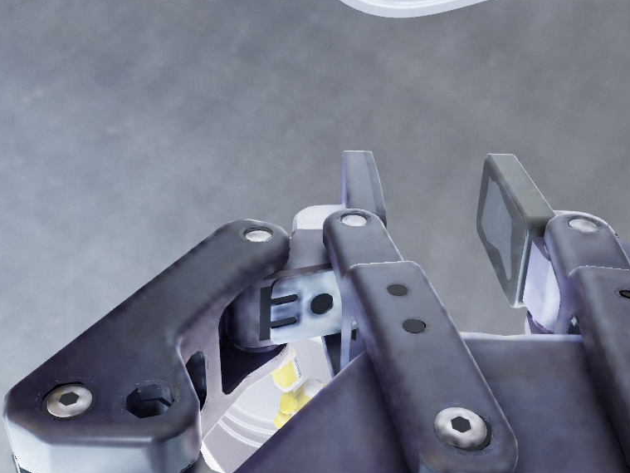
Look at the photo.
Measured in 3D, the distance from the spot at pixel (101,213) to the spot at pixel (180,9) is 4 inches.
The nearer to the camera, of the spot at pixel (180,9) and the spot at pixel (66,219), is the spot at pixel (180,9).
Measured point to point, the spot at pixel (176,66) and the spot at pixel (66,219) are 4 inches apart.
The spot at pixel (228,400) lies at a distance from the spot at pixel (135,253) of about 10 inches.
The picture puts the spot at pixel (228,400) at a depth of 5 inches.
